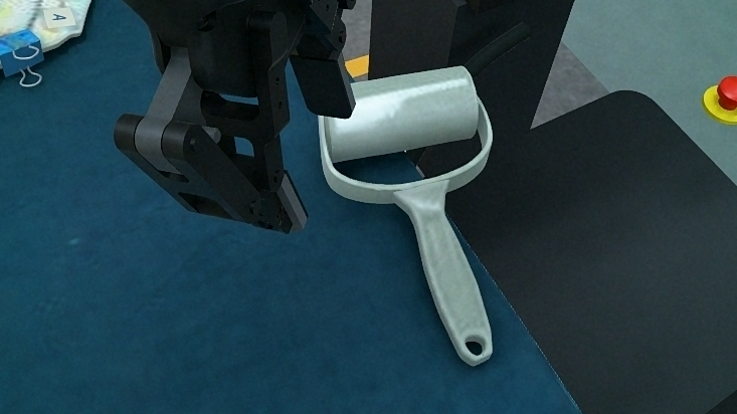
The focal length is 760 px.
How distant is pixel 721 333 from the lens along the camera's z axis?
99.9cm

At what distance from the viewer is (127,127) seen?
225mm

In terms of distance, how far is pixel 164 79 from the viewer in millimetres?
231

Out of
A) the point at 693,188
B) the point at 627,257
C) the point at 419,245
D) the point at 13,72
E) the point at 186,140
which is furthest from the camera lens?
the point at 693,188

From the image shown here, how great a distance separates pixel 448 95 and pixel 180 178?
304 millimetres

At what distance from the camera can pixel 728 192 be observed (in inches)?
44.19

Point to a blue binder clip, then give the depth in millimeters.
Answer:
(23, 43), 563 millimeters

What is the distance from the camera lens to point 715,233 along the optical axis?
1.08 meters

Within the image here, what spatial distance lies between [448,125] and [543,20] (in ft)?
0.85

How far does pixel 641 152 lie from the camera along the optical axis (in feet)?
3.80

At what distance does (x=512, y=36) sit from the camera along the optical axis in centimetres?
62.9

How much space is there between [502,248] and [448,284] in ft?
1.96

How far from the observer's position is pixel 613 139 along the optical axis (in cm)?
116.9

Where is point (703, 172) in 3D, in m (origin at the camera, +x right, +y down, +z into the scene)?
(0.504, -0.052, 1.141)

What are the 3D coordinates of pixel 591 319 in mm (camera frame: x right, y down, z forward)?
(295, 148, 1003)

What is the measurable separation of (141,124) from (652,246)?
3.168ft

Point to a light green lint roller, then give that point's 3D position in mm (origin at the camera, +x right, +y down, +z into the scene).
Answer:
(399,126), at (21, -55, 513)

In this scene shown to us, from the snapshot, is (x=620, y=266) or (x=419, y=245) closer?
(x=419, y=245)

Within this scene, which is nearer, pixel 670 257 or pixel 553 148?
pixel 670 257
